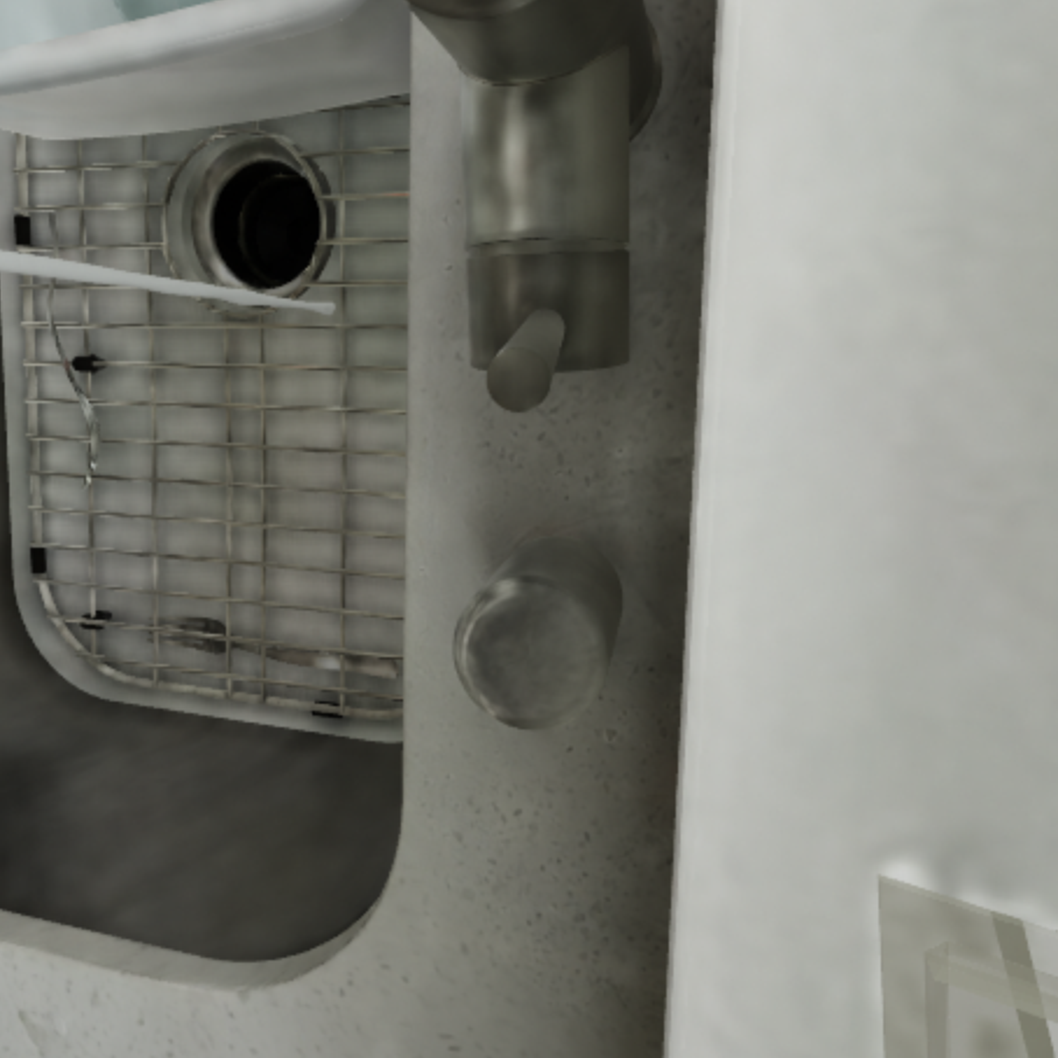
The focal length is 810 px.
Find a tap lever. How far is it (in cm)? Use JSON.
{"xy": [581, 292], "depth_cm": 19.3}
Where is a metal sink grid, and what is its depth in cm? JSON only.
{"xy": [96, 618], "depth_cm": 59.5}
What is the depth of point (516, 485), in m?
0.277
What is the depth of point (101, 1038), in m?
0.355
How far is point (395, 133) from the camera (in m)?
0.522
